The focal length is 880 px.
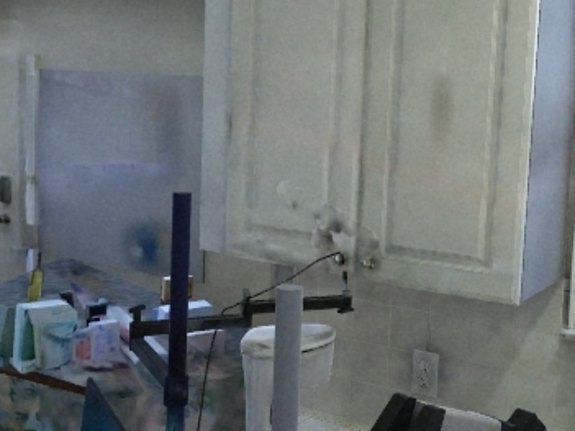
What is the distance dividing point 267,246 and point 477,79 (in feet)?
2.167

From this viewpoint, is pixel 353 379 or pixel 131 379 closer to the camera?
pixel 353 379

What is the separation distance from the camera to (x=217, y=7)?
2154 millimetres

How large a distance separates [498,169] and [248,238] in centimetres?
66.9

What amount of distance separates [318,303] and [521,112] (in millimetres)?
565

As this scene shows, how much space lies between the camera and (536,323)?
6.788 feet

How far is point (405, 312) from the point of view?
2269mm

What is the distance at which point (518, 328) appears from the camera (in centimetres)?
209.7

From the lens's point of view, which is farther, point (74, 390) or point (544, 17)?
point (74, 390)

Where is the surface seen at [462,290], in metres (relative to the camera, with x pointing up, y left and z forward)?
(-0.158, -0.368, 1.829)

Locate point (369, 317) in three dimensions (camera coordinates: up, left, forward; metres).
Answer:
(-0.268, -0.218, 2.333)

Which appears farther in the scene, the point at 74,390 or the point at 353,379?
the point at 74,390

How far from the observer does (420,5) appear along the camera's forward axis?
5.957 feet

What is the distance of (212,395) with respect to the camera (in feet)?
10.670

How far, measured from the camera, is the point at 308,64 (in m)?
1.997

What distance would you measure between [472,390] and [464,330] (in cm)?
15.3

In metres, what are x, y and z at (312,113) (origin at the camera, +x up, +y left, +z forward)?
(0.232, -0.057, 2.005)

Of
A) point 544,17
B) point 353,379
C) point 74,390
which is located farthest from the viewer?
point 74,390

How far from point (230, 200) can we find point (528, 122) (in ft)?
2.560

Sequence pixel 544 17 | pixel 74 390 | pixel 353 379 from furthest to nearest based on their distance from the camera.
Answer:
1. pixel 74 390
2. pixel 353 379
3. pixel 544 17

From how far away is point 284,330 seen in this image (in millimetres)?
930

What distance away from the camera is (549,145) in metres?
1.835

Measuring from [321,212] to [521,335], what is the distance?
0.573 metres
